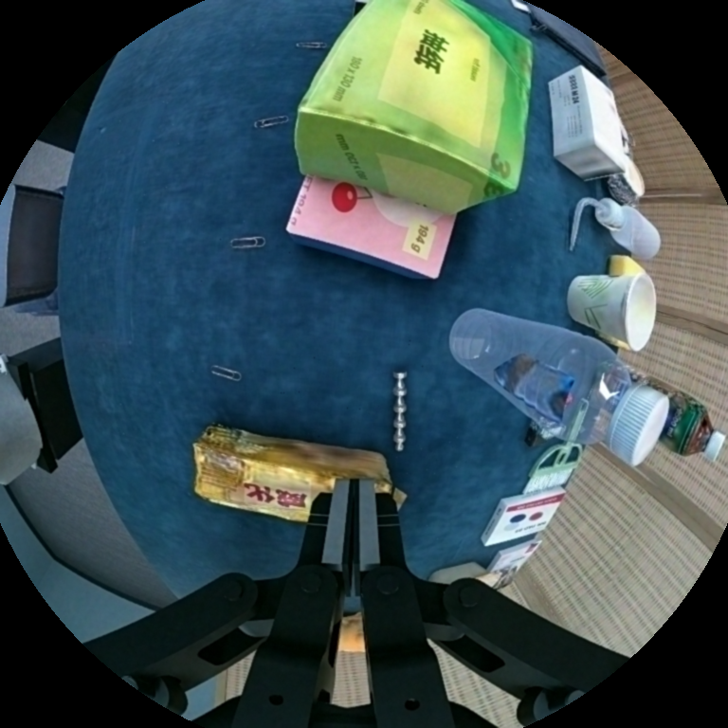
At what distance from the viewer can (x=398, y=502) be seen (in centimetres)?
21.4

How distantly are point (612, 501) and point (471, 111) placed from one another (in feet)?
3.30

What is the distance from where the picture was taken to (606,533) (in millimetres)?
469

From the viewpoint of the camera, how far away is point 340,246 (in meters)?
0.15

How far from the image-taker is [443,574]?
13.06 inches

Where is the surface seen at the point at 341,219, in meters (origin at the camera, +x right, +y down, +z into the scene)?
(-0.013, -0.083, 0.142)

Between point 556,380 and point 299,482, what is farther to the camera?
point 299,482

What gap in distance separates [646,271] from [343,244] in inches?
44.77

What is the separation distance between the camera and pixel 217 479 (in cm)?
18.4

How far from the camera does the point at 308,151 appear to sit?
96 millimetres

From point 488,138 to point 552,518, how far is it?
3.300 feet

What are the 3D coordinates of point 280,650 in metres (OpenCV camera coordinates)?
(-0.015, 0.053, 0.029)

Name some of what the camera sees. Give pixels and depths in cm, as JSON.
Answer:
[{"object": "small metal rod", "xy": [397, 437], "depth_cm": 24.0}, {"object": "green tissue pack", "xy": [391, 84], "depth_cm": 6.6}, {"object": "white box", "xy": [577, 146], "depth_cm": 14.6}, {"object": "clear water bottle", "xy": [507, 353], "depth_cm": 14.2}]

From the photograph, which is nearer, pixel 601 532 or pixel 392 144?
pixel 392 144

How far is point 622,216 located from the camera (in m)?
0.17

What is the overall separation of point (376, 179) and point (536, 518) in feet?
1.54

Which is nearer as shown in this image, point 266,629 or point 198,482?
point 266,629

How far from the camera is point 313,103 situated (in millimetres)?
65
